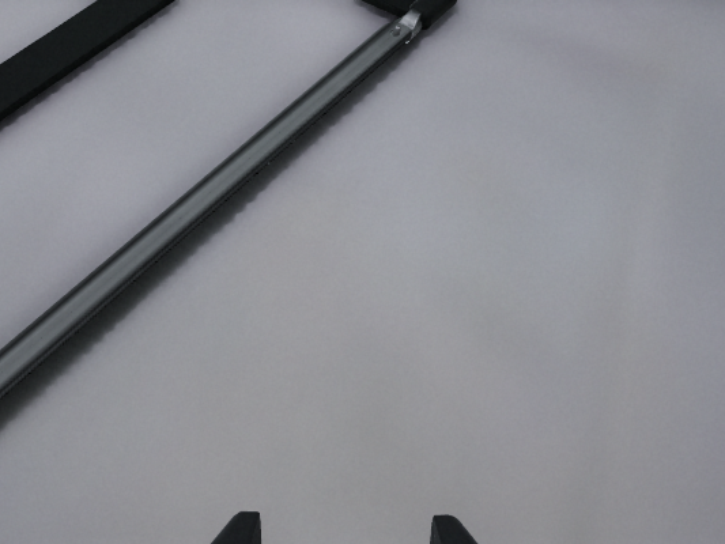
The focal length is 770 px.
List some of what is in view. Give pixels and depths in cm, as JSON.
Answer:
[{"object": "dark grey saw blade", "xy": [41, 332], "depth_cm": 20.7}]

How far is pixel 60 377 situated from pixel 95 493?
0.035 m

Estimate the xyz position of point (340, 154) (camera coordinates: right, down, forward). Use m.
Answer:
(-0.007, -0.038, 0.253)

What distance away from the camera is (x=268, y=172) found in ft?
0.815

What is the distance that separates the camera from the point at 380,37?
26.9 centimetres

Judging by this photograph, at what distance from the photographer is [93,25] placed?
271mm

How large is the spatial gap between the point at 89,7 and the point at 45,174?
0.232ft

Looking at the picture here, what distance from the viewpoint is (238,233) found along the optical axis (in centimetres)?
23.7

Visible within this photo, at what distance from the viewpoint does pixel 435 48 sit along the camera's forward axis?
0.911ft

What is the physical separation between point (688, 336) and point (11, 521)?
0.623 feet

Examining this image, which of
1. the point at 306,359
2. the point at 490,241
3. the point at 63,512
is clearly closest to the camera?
the point at 63,512

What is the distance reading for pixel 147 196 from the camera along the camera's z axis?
9.55 inches

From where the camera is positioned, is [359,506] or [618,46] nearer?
[359,506]

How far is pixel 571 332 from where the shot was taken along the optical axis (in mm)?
223

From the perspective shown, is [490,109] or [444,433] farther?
[490,109]

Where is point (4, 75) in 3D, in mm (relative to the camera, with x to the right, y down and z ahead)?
(-120, -66, 258)

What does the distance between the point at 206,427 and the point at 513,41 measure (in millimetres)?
174

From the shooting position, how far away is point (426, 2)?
27.4 centimetres
